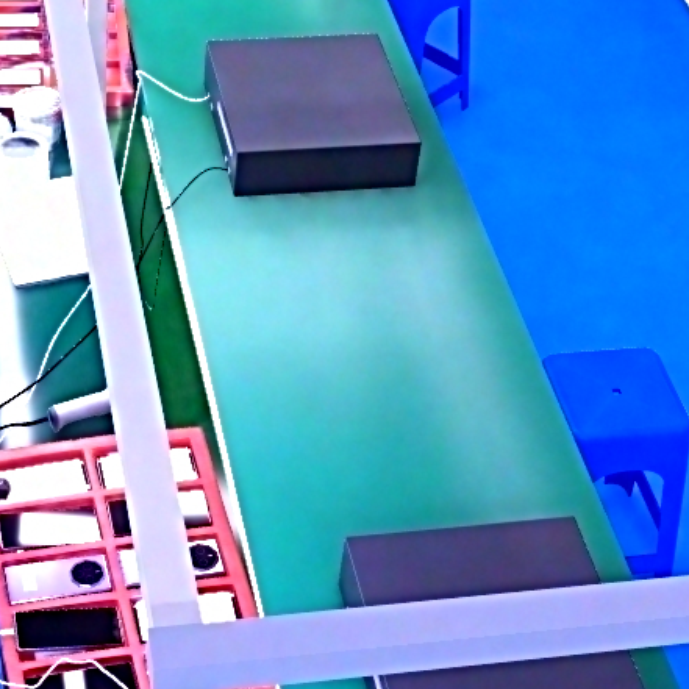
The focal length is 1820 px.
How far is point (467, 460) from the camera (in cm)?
250.5
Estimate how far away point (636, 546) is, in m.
4.042
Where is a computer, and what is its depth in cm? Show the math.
Location: (350, 107)
Edges: (214, 119), (407, 107)
Size in the image = √((407 - 214)² + (119 - 107)²) = 193 px
Actual size ≈ 31.8 cm
Depth = focal length × actual size / size in the image = 1820 × 31.8 / 193 = 299.9 cm
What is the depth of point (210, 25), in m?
3.295
